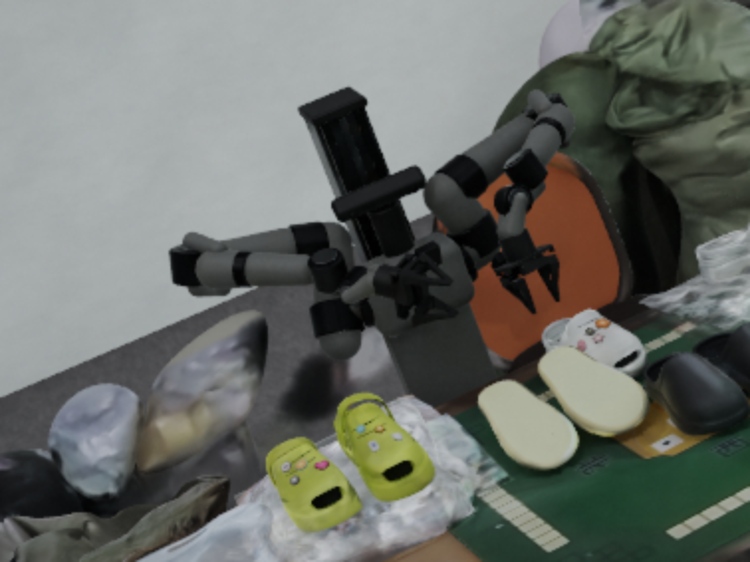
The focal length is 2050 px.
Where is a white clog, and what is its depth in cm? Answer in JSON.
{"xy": [739, 247], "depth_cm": 385.4}
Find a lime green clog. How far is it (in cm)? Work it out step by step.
Location: (296, 483)
Endpoints: (280, 498), (339, 469)
Apparent size = √((339 − 280)² + (498 − 469)²) = 66 px
True size ≈ 10.8 cm
Depth = focal length × true size / apparent size = 2050 × 10.8 / 66 = 335.5 cm
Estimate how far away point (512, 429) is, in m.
3.435
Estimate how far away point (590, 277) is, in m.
4.723
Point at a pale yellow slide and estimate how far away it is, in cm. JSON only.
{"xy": [518, 427], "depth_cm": 343.6}
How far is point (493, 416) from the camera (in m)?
3.474
